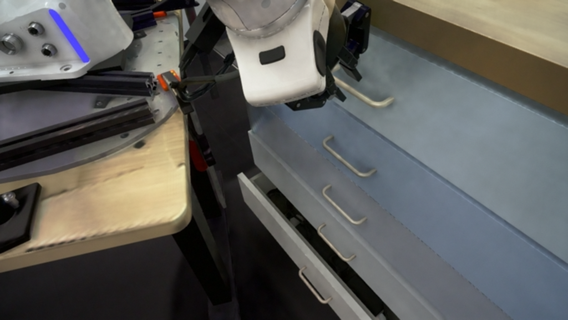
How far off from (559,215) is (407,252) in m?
0.283

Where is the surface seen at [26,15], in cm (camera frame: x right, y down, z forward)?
(-33.0, -18.5, 43.3)

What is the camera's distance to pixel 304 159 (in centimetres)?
74.8

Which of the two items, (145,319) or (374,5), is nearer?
(374,5)

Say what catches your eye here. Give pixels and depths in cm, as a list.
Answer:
- drawer [341, 191]: 67.4 cm

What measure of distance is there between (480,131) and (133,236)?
0.377 meters

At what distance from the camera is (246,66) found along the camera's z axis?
0.264 metres

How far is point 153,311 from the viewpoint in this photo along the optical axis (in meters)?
1.021

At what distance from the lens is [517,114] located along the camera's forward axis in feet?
1.020

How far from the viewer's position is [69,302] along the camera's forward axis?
1.058 meters

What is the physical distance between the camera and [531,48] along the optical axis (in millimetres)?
279

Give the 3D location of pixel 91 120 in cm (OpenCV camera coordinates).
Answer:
(-24.1, -5.0, 42.2)

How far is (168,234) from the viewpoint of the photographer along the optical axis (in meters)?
0.364

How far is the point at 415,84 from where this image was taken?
39.1cm

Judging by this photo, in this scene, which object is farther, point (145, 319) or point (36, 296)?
point (36, 296)

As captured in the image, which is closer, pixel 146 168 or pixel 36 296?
pixel 146 168

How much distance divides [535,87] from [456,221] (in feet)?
0.697

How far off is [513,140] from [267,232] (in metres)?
0.934
